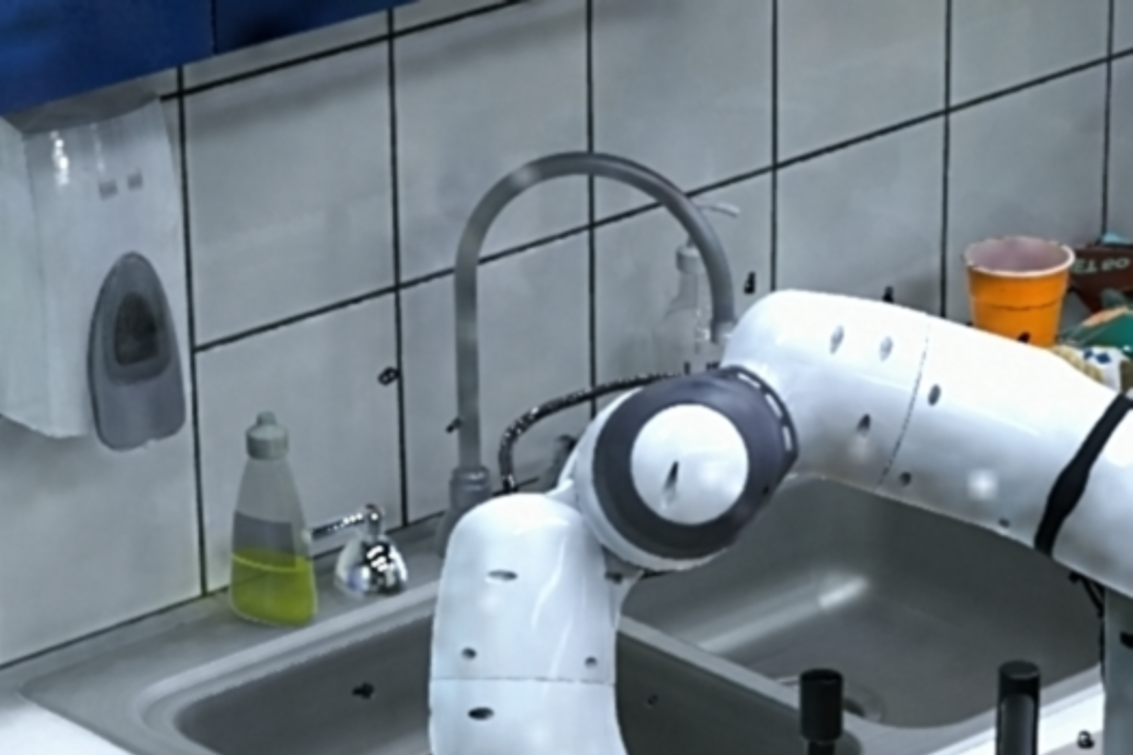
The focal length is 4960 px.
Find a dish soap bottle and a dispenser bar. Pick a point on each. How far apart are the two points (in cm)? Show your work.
Dish soap bottle: at (264, 559), depth ≈ 373.3 cm
Dispenser bar: at (154, 378), depth ≈ 356.5 cm
Difference across the image ≈ 14.4 cm
Depth difference = 373.3 − 356.5 = 16.8 cm
Distance = √(difference across the image² + depth difference²) = √(14.4² + 16.8²) = 22.1 cm
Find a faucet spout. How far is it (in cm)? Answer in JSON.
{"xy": [536, 169], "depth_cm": 371.3}
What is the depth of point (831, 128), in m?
4.097
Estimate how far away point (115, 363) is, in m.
3.542
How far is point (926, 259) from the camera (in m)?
4.225
